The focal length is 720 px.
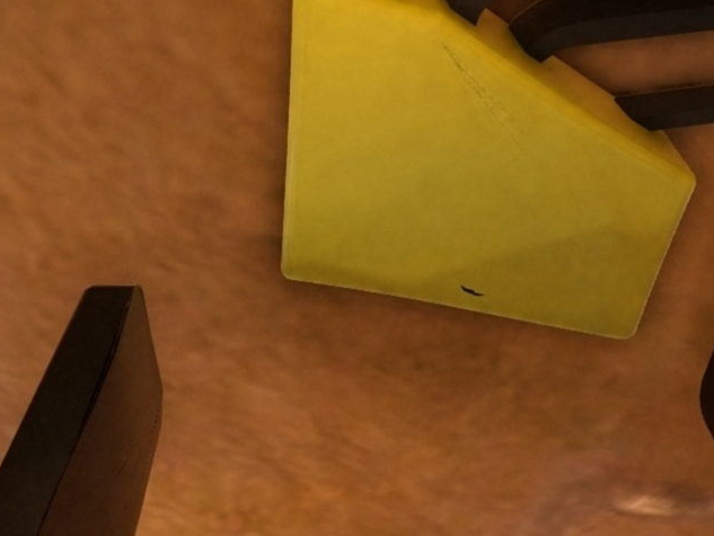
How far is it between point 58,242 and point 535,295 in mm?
76

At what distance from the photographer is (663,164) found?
0.09m

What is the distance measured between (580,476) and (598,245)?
0.260ft

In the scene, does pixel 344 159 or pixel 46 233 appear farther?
pixel 46 233

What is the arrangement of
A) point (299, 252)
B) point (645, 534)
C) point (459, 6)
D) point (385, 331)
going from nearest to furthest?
point (459, 6) → point (299, 252) → point (385, 331) → point (645, 534)

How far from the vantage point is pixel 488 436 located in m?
0.15

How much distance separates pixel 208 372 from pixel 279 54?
2.60 inches

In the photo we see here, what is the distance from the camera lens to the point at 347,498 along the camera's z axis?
16.6 cm

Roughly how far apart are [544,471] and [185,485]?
0.08 meters

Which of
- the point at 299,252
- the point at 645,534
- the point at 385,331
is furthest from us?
the point at 645,534

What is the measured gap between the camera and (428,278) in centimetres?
10.8

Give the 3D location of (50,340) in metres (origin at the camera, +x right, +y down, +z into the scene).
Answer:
(-0.056, 0.013, 0.131)

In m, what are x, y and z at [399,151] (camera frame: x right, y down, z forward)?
(0.005, -0.014, 0.090)

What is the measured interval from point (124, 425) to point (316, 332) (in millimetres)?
59

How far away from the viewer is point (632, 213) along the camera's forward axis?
0.10 m

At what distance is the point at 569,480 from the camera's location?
0.16 metres

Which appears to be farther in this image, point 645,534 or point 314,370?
point 645,534

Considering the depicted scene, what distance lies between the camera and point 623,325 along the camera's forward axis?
114mm

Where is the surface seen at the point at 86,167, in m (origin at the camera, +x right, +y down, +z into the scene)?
(-0.041, -0.015, 0.109)

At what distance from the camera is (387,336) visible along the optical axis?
13.3cm

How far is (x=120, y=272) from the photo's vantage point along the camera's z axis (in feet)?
0.40

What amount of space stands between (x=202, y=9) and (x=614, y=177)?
58mm

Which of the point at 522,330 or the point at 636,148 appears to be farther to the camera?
the point at 522,330
